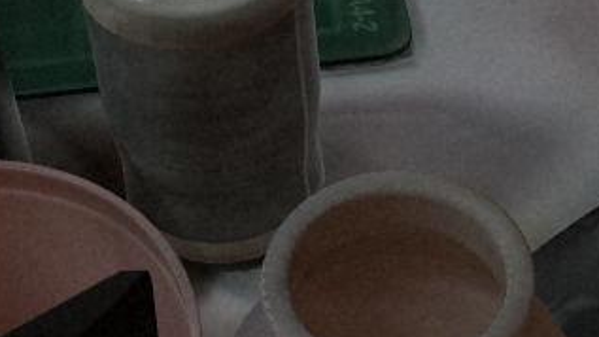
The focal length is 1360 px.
Between the point at <297, 195> and the point at <378, 44>, the one closer to the camera is the point at <297, 195>.
When the point at <51, 334> and the point at <165, 112> are compared by distance to the camera, the closer is the point at <51, 334>.
The real-world distance between the point at <569, 296> and the point at <144, 14> is approximately 0.075 m.
The scene depth at the point at <569, 296> is 0.203 m.
Looking through the camera, the point at <184, 63> is about 0.196 m away.
The straight-line distance between the point at <184, 63> and the point at <378, 44> is 0.075 m.
